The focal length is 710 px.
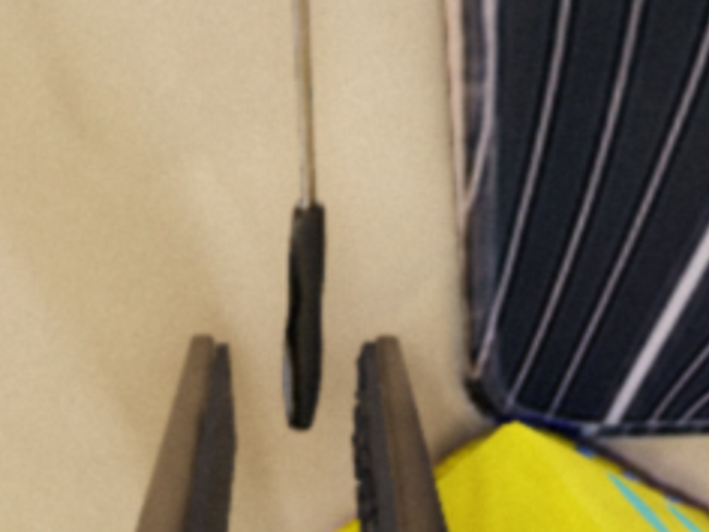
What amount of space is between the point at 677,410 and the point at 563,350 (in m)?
0.026

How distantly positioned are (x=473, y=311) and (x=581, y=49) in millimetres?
43

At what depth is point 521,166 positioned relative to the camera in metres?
0.103

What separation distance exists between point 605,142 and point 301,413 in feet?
0.224

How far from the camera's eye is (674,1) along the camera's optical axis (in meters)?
0.090

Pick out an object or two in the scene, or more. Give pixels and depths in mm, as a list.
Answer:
- small screwdriver [307,220]: 108 mm

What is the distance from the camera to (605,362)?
12.3 centimetres

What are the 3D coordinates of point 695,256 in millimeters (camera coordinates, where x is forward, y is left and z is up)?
(111, -51, 1)

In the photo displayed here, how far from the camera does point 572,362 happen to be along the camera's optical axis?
123 mm

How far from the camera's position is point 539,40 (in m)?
0.093

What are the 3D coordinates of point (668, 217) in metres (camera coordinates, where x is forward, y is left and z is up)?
(0.107, -0.045, 0.007)

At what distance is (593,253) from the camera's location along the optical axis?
111 millimetres

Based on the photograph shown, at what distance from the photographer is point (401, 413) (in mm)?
104

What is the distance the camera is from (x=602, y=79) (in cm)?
9.6
